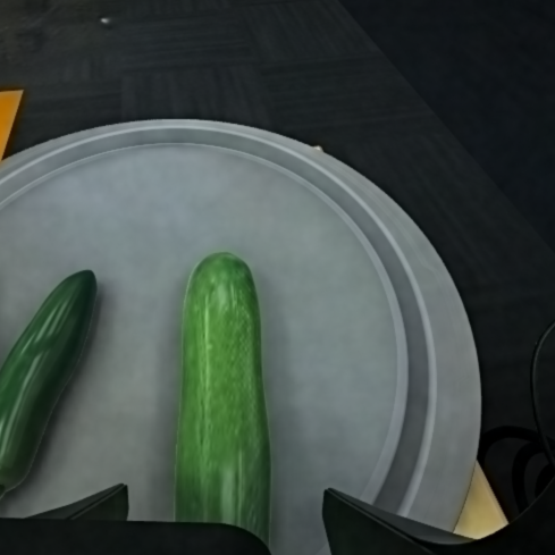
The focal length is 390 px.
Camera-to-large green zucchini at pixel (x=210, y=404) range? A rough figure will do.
17 centimetres
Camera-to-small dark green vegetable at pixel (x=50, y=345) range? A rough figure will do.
18 centimetres
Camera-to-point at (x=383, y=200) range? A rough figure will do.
28 centimetres
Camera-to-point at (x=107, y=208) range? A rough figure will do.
27 centimetres
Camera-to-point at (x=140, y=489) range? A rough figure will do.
19 centimetres
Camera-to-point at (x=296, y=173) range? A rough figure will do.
30 centimetres
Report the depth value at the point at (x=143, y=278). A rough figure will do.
24 centimetres
